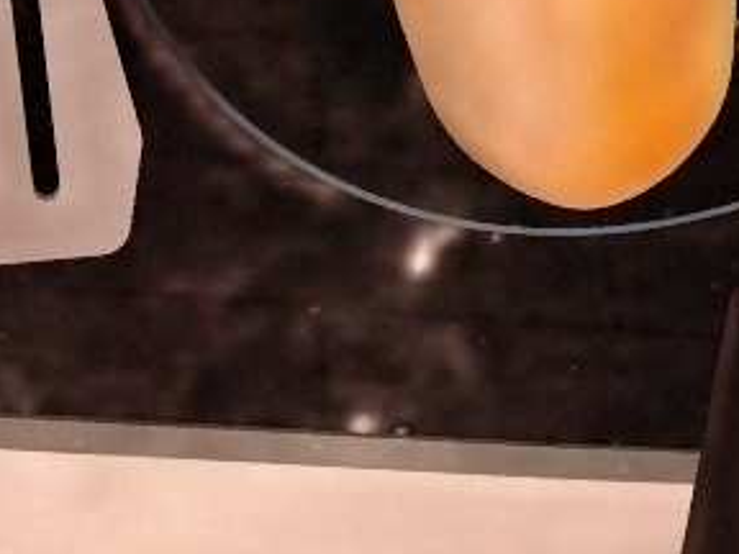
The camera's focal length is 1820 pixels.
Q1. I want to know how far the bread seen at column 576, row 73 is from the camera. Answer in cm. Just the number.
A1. 16.0

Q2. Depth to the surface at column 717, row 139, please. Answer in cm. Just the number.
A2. 20.1

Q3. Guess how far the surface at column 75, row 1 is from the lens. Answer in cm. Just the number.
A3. 17.2

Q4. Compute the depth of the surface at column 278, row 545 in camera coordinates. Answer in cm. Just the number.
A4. 24.0

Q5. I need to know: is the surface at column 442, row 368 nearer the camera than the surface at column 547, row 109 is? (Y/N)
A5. N

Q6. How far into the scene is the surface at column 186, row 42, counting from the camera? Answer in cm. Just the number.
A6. 18.5

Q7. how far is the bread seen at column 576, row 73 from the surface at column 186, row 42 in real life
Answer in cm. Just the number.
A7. 4.5

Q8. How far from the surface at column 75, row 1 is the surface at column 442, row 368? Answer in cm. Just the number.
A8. 7.0

